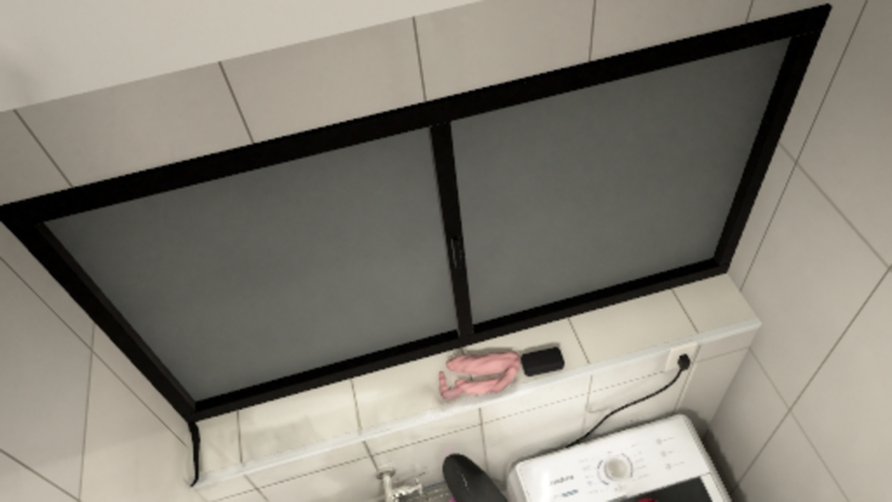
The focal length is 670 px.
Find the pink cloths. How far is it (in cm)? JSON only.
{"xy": [462, 366], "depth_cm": 177.8}
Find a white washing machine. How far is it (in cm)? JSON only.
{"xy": [654, 461], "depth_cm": 197.2}
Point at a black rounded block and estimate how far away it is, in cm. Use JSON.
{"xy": [554, 354], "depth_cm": 176.7}
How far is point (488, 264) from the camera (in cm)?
164.8
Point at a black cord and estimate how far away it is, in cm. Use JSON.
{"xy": [683, 363], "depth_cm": 180.1}
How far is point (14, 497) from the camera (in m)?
0.986
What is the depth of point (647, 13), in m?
1.182
